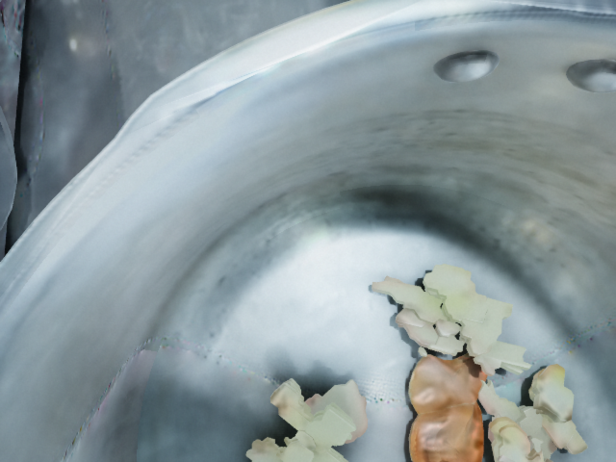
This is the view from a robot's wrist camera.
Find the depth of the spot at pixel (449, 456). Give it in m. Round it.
around 0.26 metres
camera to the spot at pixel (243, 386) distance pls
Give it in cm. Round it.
around 28 centimetres
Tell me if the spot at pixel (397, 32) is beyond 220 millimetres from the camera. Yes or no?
no
